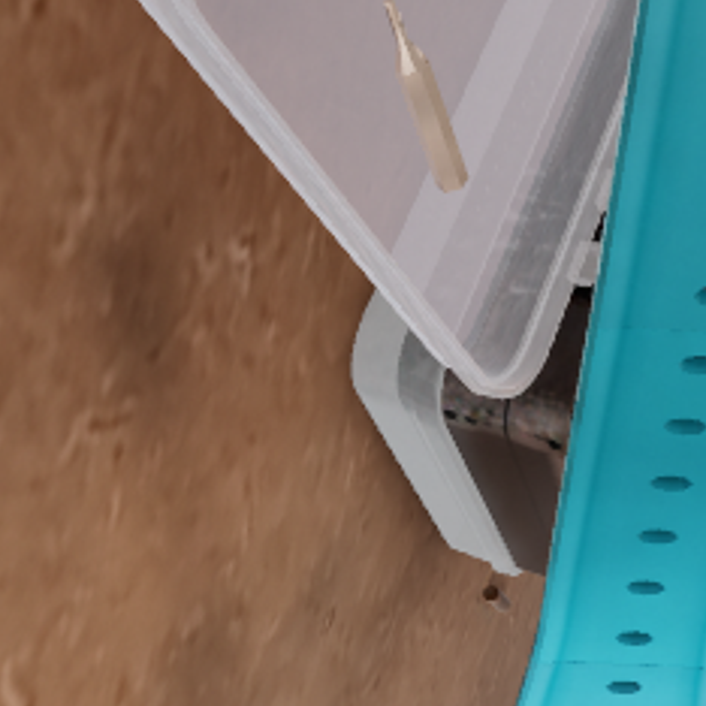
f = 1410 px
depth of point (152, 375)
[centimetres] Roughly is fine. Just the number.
17
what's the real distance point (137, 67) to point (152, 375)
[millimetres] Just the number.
38
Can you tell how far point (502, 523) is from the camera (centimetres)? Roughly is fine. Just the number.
25
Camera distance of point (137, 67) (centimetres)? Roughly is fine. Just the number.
15
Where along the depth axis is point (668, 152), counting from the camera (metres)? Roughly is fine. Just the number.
0.09
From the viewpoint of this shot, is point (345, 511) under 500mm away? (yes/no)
Yes.
